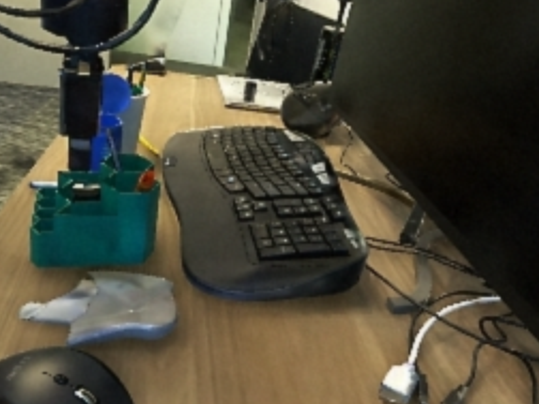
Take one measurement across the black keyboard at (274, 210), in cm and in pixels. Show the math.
Real size ≈ 21.6 cm
Opposite edges: (180, 223), (346, 201)
Size in the image = sqrt((346 - 180)^2 + (223 - 201)^2) = 167 px
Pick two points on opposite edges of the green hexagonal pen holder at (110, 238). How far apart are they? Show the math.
Real size ≈ 13.0 cm
Opposite edges: (34, 210), (157, 210)
Size in the image = 157 - 34 = 123 px
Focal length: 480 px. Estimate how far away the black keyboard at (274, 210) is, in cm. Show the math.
Distance = focal length * real size / size in the image = 480 * 21.6 / 167 = 62.1 cm
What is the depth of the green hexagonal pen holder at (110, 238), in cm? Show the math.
Distance = focal length * real size / size in the image = 480 * 13.0 / 123 = 50.7 cm
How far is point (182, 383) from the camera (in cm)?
38.1
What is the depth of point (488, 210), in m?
0.43
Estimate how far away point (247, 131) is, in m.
0.85
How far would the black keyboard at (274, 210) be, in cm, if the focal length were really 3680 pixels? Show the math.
Distance = focal length * real size / size in the image = 3680 * 21.6 / 167 = 476.0 cm
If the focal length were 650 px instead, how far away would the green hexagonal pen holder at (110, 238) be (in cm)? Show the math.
Distance = focal length * real size / size in the image = 650 * 13.0 / 123 = 68.7 cm
